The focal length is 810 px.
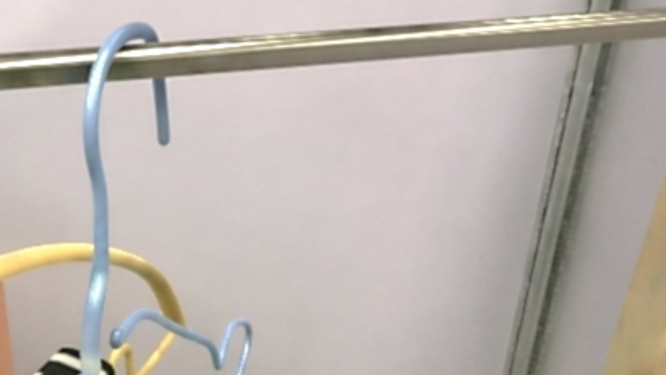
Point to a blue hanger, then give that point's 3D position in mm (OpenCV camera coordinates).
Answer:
(94, 314), at (-65, 34, 211)

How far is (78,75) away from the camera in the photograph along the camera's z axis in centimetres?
20.5

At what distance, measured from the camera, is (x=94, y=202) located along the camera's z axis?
0.679 feet

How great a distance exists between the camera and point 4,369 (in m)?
0.66

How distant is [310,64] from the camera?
236 mm
